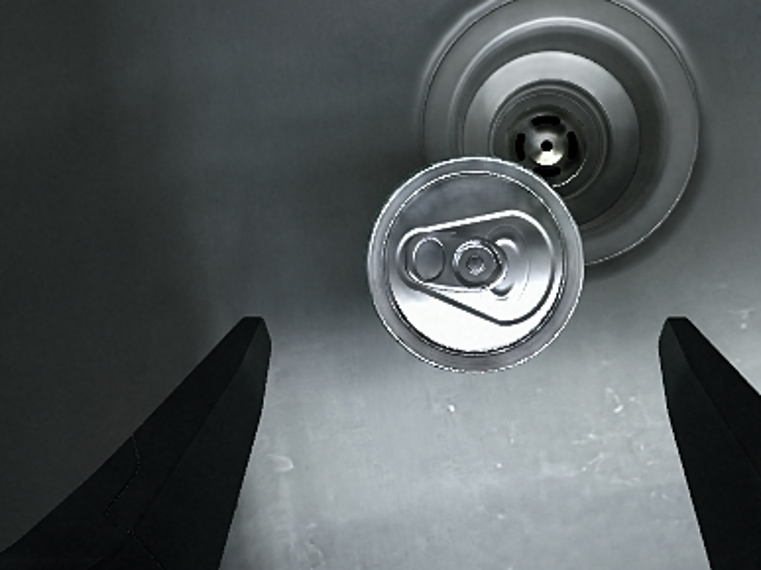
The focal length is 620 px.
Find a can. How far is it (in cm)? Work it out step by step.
Pixel: (465, 303)
Endpoints: (364, 263), (584, 263)
Apparent span = 584 - 364 = 220 px
Real span: about 5.4 cm
Distance = focal length * real span / apparent span = 620 * 5.4 / 220 = 15.2 cm
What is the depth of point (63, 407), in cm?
18.0
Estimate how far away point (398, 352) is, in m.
0.256
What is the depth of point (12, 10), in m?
0.180
